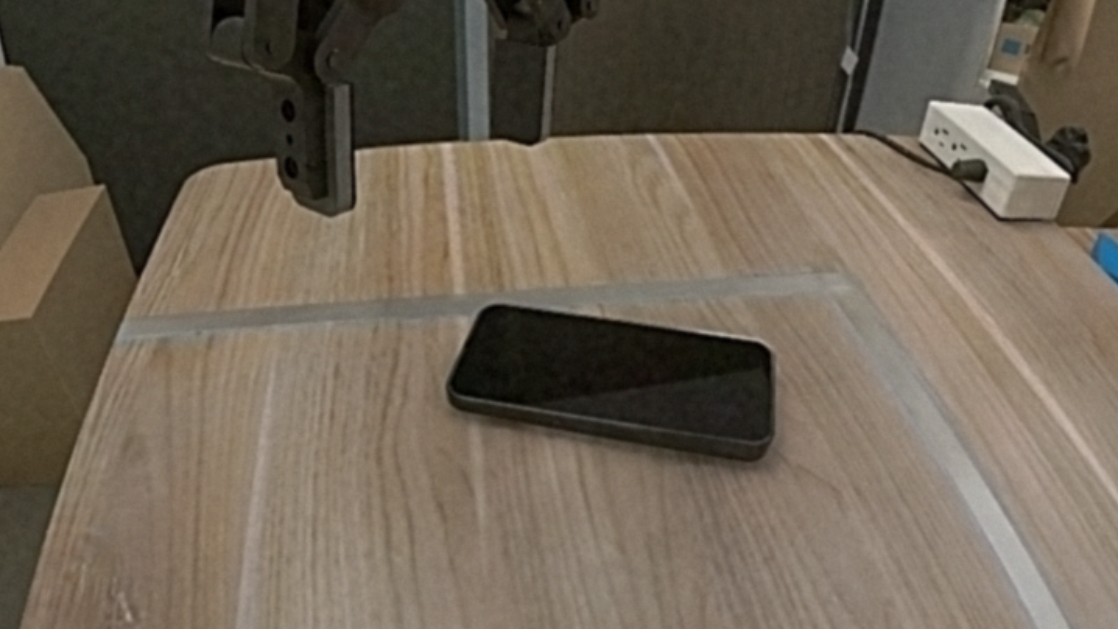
- Depth reading at the black phone? A rough figure will do. Reply in plain English.
- In camera coordinates, the black phone has a depth of 39 centimeters.
- What would the black phone measure tip to tip? A rough figure will do. Reply in plain English.
- The maximum extent of the black phone is roughly 17 centimeters.
